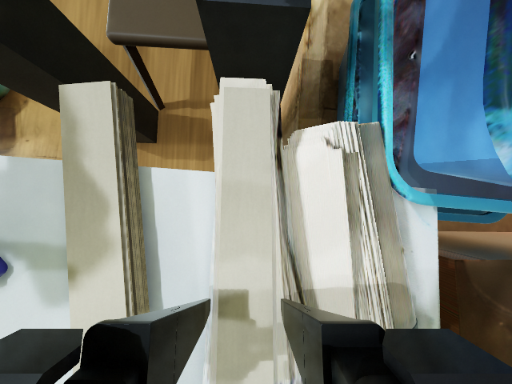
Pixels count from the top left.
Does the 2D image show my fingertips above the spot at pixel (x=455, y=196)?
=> No.
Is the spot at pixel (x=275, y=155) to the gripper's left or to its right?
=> In this image, the spot at pixel (x=275, y=155) sits on the gripper's right.
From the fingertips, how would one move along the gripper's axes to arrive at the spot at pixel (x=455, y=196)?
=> In gripper coordinates, the offset from the fingertips to the spot at pixel (x=455, y=196) is 23.6 cm to the right, 9.5 cm up and 3.4 cm forward.
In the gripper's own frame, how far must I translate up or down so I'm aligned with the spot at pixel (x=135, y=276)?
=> The TCP, moving up or down in the gripper's frame to center on the spot at pixel (x=135, y=276), needs to go 1.8 cm up.
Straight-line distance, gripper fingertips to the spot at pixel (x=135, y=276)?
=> The separation between the fingertips and the spot at pixel (x=135, y=276) measures 10.5 cm.
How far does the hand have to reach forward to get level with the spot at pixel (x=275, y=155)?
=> The along-axis distance from the fingertips to the spot at pixel (x=275, y=155) works out to 0.6 cm.
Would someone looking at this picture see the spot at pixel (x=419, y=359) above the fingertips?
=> No.
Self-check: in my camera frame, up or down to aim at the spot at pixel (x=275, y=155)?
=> Seen from the hand camera, aiming at the spot at pixel (x=275, y=155) calls for a shift up.
